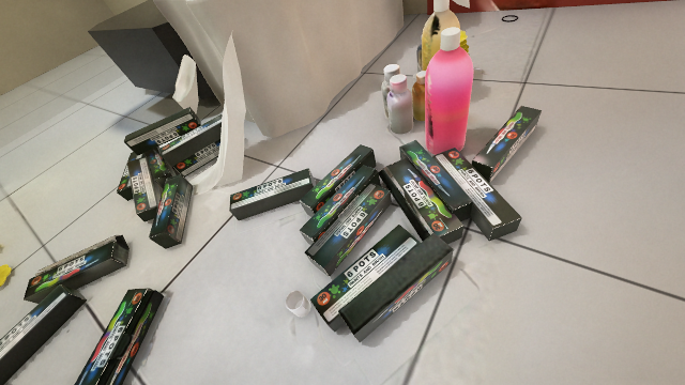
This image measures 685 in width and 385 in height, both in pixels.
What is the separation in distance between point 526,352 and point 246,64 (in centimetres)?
62.9

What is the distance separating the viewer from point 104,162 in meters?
0.81

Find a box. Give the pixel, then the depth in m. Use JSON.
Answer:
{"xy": [291, 191], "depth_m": 0.493}

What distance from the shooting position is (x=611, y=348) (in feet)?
0.91

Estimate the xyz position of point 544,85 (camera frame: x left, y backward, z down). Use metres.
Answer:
(-0.418, -0.560, -0.223)

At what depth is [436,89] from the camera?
1.322ft

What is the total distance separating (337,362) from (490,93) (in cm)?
58.9

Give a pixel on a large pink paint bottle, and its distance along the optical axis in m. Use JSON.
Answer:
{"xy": [439, 133], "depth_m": 0.458}

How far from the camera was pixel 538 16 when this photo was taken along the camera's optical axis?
29.34 inches

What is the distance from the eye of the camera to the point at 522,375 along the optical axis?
0.28 metres

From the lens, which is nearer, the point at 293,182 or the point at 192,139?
the point at 293,182

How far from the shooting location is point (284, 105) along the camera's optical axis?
62.0 cm

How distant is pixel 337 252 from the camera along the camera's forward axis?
0.39m

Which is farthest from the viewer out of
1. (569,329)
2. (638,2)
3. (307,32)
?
(638,2)

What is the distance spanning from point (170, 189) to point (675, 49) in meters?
1.05

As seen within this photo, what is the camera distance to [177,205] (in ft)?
1.78

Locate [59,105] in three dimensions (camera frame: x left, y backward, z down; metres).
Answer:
(1.351, -1.289, -0.416)

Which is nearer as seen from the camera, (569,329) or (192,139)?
(569,329)

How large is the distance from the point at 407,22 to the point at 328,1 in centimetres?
44.0
